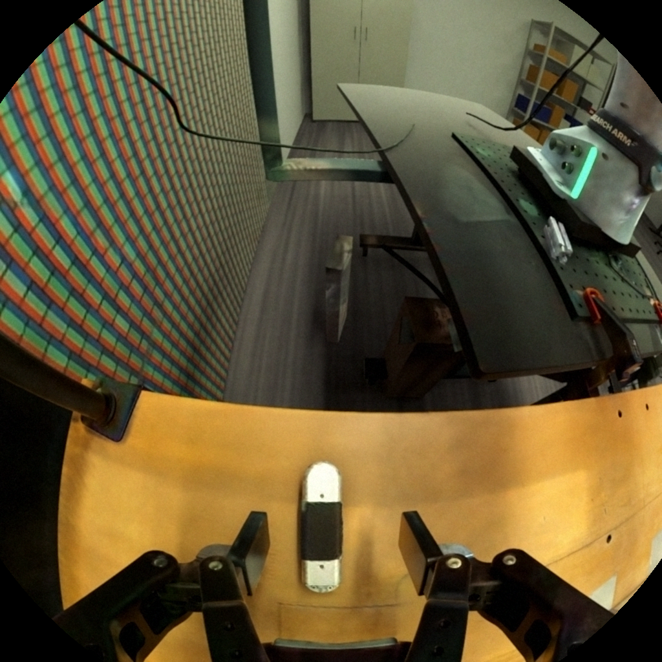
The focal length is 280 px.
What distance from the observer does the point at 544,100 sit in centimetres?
25.4

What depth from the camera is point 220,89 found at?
60.3cm

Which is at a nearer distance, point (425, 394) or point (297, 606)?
point (297, 606)

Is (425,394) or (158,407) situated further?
(425,394)

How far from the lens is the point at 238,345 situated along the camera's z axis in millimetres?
1051

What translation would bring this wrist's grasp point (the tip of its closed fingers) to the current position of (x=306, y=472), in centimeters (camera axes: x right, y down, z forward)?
(-1.6, -0.9, 3.7)

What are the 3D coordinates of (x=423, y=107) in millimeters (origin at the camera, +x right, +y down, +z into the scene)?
(248, -602, 546)

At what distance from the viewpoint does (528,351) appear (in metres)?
0.193

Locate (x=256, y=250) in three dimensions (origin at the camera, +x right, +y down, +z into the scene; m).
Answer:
(-0.371, -0.403, 1.314)

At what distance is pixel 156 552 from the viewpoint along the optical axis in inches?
2.29

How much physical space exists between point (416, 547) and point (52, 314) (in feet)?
1.496

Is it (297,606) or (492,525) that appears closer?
(297,606)

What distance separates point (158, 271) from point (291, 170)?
1.188ft

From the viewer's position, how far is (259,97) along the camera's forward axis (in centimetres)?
27.5

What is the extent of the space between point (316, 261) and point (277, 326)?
38.6cm

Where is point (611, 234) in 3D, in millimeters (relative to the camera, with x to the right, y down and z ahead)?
(354, -122, 204)

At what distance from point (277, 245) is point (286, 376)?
0.696 metres

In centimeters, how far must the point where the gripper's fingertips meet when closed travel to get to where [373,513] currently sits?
5.7

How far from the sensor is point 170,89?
1.246 ft

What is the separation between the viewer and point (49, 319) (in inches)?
9.26

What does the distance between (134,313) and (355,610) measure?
55.8 centimetres

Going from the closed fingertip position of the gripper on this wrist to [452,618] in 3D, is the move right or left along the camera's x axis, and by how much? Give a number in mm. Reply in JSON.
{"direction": "right", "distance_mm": 27}

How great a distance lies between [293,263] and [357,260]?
0.302m

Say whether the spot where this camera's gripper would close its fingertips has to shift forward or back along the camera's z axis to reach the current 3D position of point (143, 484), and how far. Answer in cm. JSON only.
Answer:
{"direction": "forward", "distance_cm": 4.4}

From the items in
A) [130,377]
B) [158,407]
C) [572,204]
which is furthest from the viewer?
[130,377]

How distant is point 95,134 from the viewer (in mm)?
241

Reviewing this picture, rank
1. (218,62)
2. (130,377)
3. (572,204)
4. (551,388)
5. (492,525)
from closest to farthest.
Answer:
(492,525) → (572,204) → (130,377) → (218,62) → (551,388)
